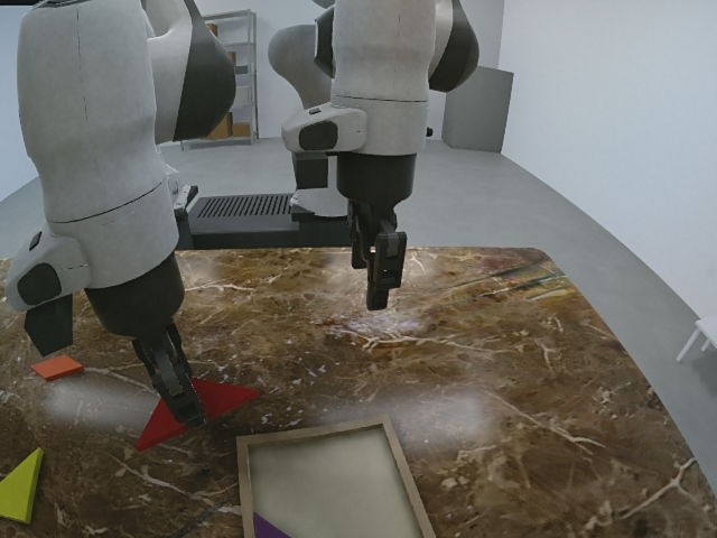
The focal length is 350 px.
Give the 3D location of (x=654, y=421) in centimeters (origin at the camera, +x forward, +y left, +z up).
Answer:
(30.6, -39.2, -20.2)

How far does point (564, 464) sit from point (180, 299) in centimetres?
40.0

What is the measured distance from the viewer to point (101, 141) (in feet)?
0.436

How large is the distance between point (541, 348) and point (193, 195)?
0.841 meters

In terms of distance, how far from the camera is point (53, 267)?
0.477ft

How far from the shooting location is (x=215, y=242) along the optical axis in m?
0.871

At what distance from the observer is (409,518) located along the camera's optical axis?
24.8cm

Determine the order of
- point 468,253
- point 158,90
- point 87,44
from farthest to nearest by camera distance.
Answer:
point 468,253 > point 158,90 > point 87,44

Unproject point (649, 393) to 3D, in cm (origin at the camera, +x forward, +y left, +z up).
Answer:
(34.4, -41.2, -17.7)

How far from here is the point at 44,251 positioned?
14.0 cm

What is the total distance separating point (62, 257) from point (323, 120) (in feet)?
0.683

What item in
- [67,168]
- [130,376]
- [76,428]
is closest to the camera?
[67,168]

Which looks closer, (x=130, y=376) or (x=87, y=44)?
(x=87, y=44)

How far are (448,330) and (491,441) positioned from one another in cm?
17.5

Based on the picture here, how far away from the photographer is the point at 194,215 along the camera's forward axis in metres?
0.934

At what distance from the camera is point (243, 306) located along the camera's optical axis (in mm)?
482

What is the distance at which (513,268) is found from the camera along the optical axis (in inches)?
23.54

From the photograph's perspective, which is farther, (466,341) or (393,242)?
(466,341)

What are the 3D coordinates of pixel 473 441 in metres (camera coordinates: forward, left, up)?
(0.318, -0.120, -0.180)

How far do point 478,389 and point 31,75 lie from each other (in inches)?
18.70

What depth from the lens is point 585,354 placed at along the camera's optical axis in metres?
0.416

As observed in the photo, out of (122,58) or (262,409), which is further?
(262,409)

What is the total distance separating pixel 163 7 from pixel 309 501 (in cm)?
46.7
